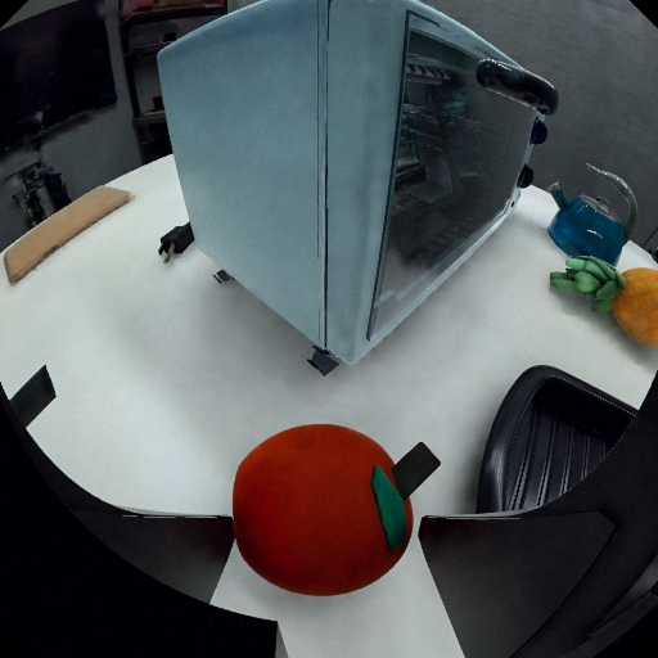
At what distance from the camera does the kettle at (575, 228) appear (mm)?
298

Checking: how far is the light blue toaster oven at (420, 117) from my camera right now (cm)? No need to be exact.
9

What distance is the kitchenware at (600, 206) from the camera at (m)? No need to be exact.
0.27

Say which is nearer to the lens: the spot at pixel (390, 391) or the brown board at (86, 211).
spot at pixel (390, 391)

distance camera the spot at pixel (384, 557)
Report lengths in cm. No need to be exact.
9

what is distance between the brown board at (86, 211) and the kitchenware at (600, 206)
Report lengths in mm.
797

